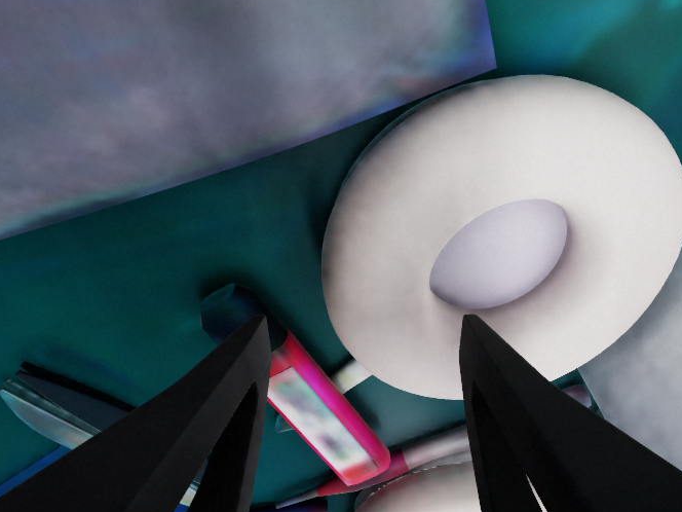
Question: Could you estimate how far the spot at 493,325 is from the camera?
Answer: about 14.1 cm

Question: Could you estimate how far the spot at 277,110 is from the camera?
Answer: about 10.4 cm

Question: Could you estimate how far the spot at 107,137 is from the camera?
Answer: about 10.2 cm

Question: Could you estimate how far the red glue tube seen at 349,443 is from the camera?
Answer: about 16.6 cm

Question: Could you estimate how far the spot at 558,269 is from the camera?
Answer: about 13.9 cm

